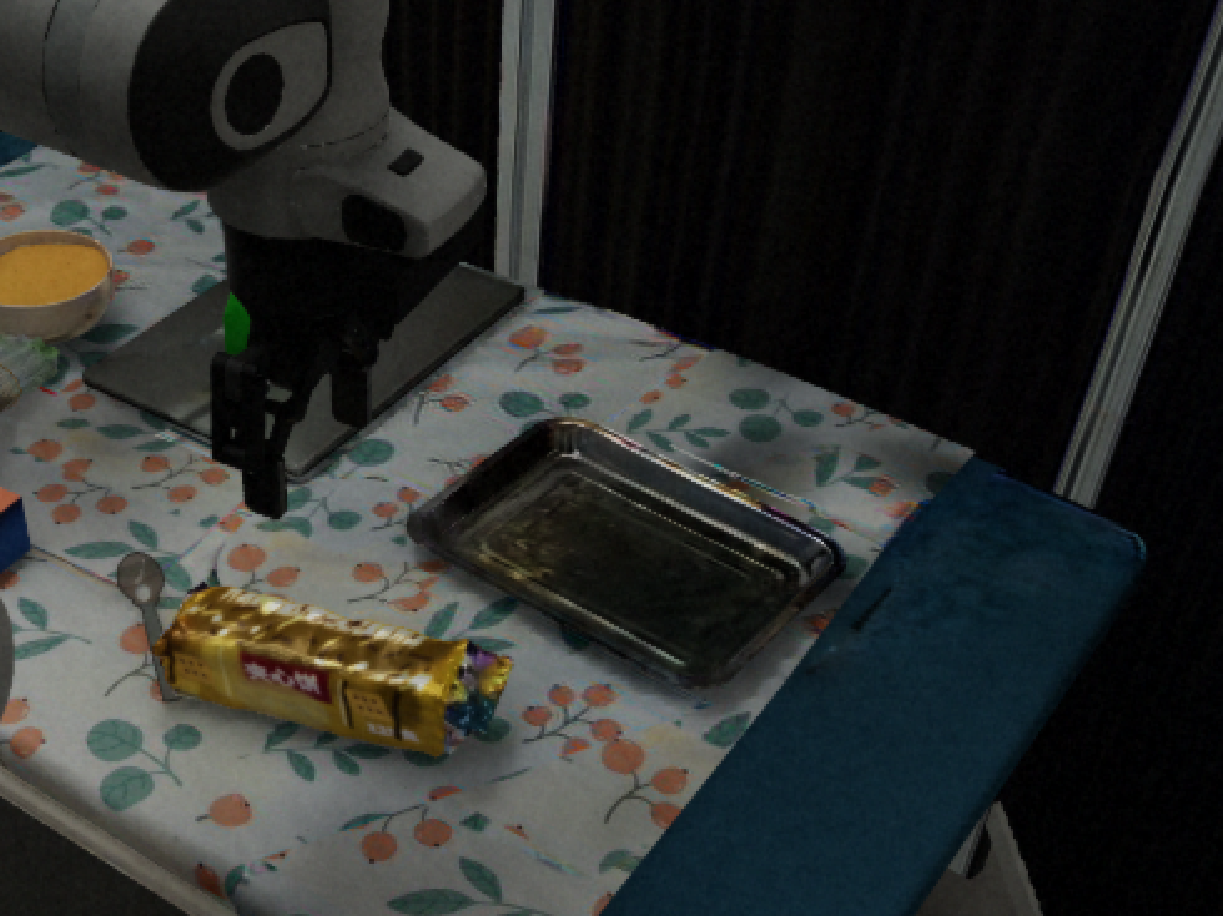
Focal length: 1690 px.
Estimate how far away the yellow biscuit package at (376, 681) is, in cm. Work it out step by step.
Actual size: about 20.4 cm
Edges: (162, 633), (494, 708)
Size in pixels = sqrt((494 - 162)^2 + (708 - 633)^2) = 340 px
Distance from the camera = focal length * actual size / size in pixels = 1690 * 20.4 / 340 = 101.4 cm
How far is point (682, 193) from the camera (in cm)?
145.2
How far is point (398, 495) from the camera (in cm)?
119.4
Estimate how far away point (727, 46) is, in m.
1.36
